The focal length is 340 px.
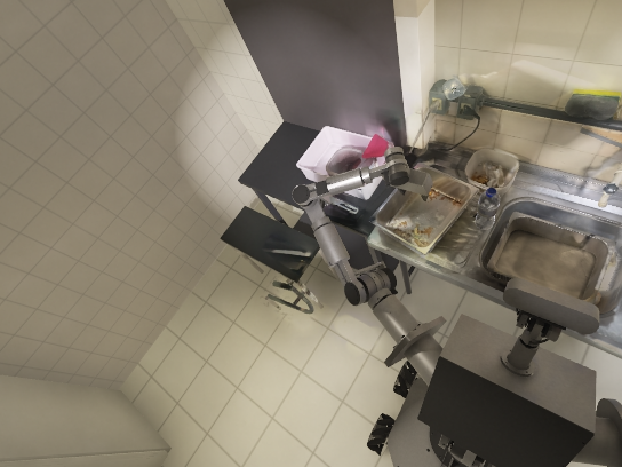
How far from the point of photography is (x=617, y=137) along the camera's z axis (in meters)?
0.995

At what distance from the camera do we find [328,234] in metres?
0.992

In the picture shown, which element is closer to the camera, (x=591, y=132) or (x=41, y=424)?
(x=591, y=132)

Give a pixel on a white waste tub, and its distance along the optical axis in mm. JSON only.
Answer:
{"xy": [508, 167], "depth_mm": 1318}

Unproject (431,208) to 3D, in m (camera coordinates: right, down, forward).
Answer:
(0.484, -0.096, 1.370)

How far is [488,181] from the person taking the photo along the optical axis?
1.312m

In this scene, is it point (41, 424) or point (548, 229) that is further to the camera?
point (41, 424)

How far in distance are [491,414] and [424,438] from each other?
2.912ft

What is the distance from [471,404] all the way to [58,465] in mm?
1703

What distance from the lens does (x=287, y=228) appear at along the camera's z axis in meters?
1.971

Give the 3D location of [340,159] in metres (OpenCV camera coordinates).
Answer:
(0.127, -0.321, 1.518)

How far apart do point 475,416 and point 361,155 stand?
1.038 meters

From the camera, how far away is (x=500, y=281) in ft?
3.783

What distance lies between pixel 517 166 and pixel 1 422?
2335 mm

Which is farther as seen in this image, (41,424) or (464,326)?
(41,424)

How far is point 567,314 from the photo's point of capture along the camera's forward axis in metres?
0.603

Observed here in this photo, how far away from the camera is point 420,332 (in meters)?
0.818

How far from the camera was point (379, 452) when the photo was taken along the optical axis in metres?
1.629
